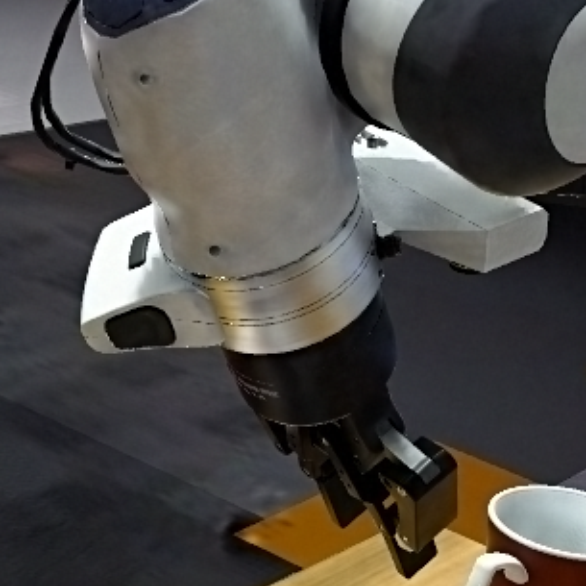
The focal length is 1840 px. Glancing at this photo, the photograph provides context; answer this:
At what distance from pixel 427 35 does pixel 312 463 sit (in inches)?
11.09

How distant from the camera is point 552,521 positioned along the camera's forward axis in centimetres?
109.7

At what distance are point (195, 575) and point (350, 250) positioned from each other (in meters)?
2.077

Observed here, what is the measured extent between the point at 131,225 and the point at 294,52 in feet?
0.490

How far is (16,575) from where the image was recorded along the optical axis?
2.686 meters

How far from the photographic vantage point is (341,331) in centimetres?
77.0

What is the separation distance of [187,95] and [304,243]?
88 mm

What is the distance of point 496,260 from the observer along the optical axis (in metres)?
0.784

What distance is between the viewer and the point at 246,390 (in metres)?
0.805

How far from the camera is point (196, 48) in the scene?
2.171ft

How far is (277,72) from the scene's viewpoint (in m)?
0.682

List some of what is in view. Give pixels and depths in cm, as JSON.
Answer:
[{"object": "red mug", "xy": [561, 560], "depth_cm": 101.2}]

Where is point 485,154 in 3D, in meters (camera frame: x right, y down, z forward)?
(0.070, -0.050, 0.670)

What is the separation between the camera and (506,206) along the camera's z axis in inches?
31.12

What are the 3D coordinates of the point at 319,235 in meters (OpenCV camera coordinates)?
(0.011, -0.023, 0.729)
